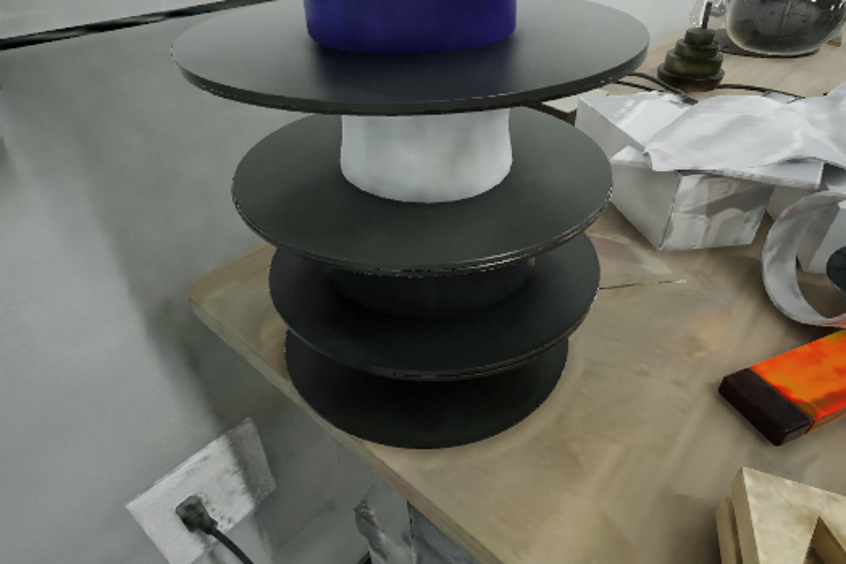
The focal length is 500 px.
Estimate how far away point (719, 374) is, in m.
0.332
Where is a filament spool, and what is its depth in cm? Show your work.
Position in the image: (496, 317)
Edge pixels: (268, 280), (598, 283)
Apparent size = √((598 - 268)² + (283 - 280)²) = 330 px
Actual size ≈ 19.2 cm
Distance from the camera = focal length · actual size / apparent size = 500 · 19.2 / 330 = 29.1 cm
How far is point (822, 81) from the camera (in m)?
0.792
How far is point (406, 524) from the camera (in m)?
0.665
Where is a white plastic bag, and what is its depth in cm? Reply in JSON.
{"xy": [753, 133], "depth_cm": 41.7}
